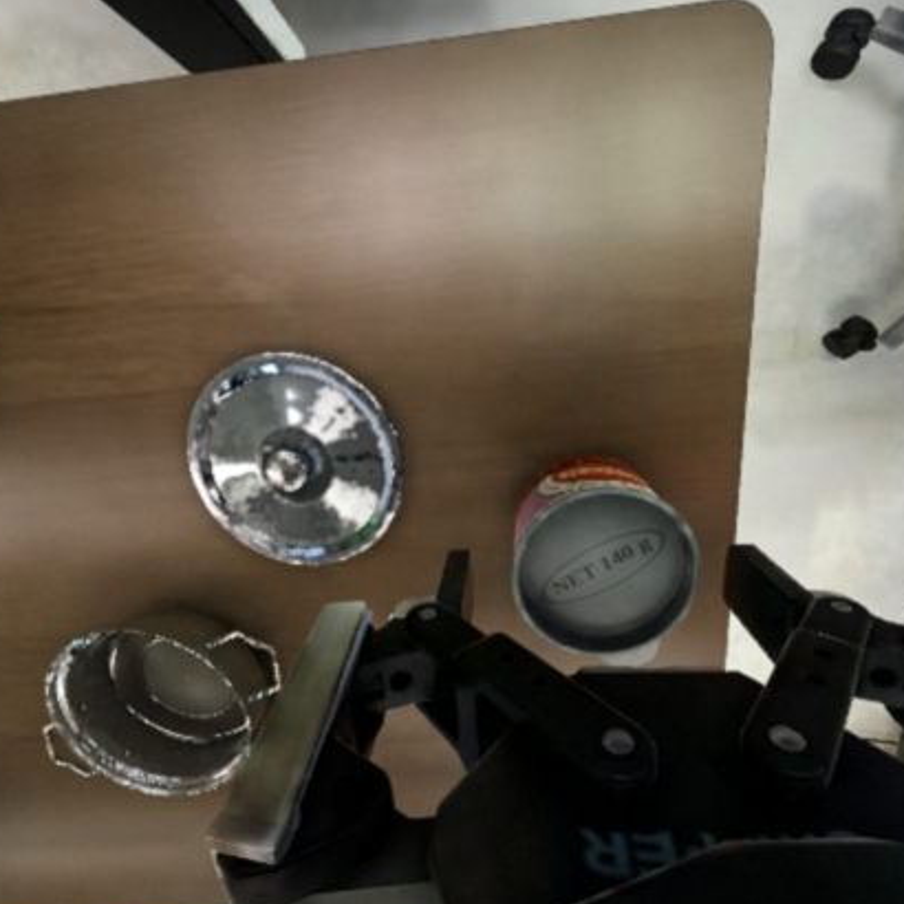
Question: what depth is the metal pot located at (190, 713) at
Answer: 26.3 cm.

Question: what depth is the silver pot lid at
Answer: 21.6 cm.

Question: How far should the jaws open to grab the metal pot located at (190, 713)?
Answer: 9.9 cm.

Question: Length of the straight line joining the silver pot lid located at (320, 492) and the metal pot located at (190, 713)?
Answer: 15.8 cm.

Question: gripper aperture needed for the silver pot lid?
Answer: 9.8 cm.

